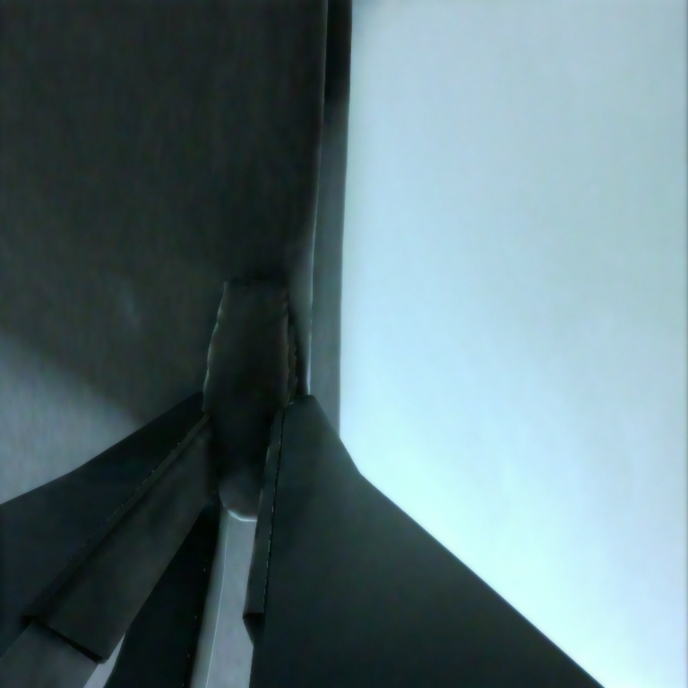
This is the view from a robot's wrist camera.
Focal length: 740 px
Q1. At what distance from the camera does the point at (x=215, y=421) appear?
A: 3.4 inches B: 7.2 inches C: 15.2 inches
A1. A

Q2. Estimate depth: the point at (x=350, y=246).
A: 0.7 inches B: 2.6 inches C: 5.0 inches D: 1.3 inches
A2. C

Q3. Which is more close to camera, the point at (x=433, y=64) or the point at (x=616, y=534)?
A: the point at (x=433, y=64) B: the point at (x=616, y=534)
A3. A

